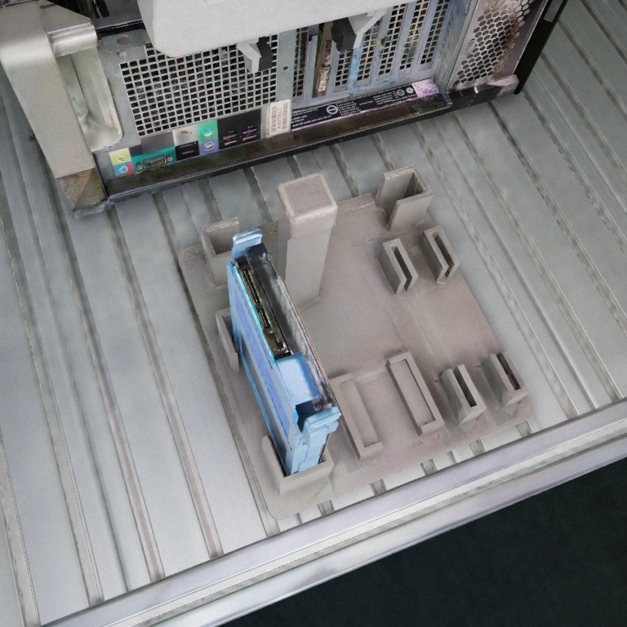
Looking from the camera, how much further away is pixel 486,575 than pixel 176,620 (cm)? A rough figure will do. Write numbers in words.
eighty-two centimetres
Looking from the camera, how much further away is pixel 437,626 than pixel 140,378 (cm)? A rough figure will do. Write numbers in words.
seventy-one centimetres
Looking from the camera, how much further away is pixel 521,580 than pixel 416,230 (cm)? A rough figure will do. Write numbers in words.
sixty-nine centimetres
Looking from the camera, how much further away is pixel 349,224 than the hard drive at 295,419 (cm)? A rough figure will do. Write numbers in words.
twenty-one centimetres
How far is it from the hard drive at 295,419 over to pixel 416,230 (cm)? A rough figure will do. Write numbers in words.
twenty-six centimetres
Next, the distance between pixel 437,626 and pixel 486,575. (in cm) A rough figure will do. Write numbers in words.
thirteen centimetres
